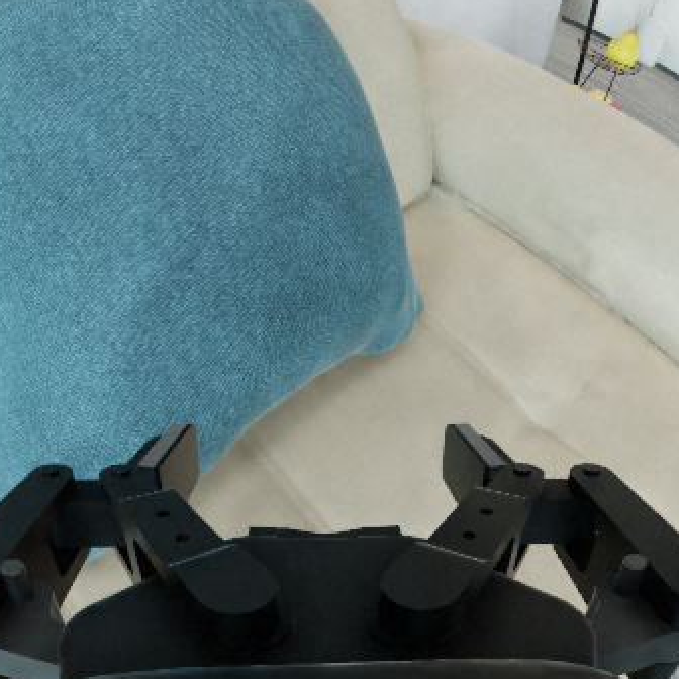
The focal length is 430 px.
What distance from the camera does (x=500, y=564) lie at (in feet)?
0.267

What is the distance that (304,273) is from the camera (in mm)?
214

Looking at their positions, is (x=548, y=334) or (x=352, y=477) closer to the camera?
(x=352, y=477)

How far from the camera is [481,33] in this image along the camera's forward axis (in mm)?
1034

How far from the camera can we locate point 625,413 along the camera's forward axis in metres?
0.353

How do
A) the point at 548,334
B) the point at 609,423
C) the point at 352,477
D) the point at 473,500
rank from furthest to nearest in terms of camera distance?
the point at 548,334
the point at 609,423
the point at 352,477
the point at 473,500

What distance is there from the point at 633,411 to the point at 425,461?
221mm

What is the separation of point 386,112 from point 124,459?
41.9 cm

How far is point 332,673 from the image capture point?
0.024 meters

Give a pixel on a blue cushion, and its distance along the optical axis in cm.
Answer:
(124,205), 16.7 cm

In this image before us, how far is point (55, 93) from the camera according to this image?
0.138 metres

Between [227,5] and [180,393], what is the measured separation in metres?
0.196

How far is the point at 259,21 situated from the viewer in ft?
0.577

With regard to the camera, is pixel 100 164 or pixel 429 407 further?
pixel 429 407

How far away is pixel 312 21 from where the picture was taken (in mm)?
200

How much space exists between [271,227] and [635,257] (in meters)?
0.411

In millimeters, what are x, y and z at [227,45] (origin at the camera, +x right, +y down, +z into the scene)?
(-55, -141, 169)

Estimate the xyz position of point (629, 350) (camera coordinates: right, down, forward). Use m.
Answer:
(0.311, 0.022, 0.394)
